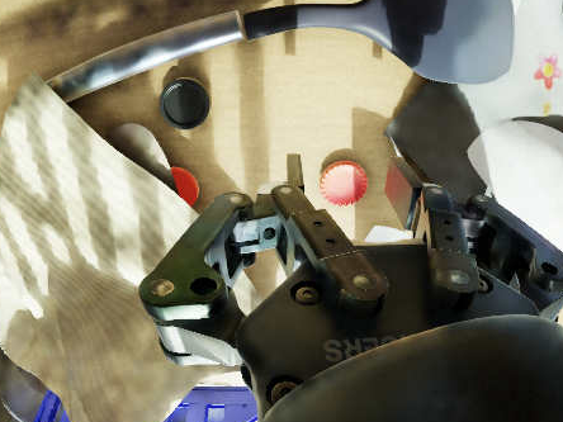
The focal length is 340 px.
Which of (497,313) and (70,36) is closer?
(497,313)

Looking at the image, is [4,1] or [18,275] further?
[18,275]

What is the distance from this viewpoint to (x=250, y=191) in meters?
0.23

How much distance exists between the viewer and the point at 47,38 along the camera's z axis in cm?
16.6

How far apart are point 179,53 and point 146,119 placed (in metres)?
0.06

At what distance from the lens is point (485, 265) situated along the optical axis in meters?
0.12

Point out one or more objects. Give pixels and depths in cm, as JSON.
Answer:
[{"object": "utensil", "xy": [476, 34], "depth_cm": 15.2}, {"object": "red disc", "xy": [350, 186], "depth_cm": 21.9}, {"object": "black cylinder", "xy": [175, 100], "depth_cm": 18.8}]

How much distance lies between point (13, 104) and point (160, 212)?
12.3 centimetres

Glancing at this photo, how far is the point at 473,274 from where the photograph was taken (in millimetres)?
75

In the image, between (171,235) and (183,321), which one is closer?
(183,321)

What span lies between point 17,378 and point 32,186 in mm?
377

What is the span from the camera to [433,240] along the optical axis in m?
0.09

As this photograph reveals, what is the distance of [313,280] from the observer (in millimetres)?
87

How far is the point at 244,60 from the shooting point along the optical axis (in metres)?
0.18

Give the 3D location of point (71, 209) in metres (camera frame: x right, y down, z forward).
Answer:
(-0.140, -0.001, 0.195)

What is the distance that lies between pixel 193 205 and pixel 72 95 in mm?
113

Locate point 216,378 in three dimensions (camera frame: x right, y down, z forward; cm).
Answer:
(-7.8, 19.6, 35.8)

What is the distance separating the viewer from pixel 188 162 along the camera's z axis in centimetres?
21.6
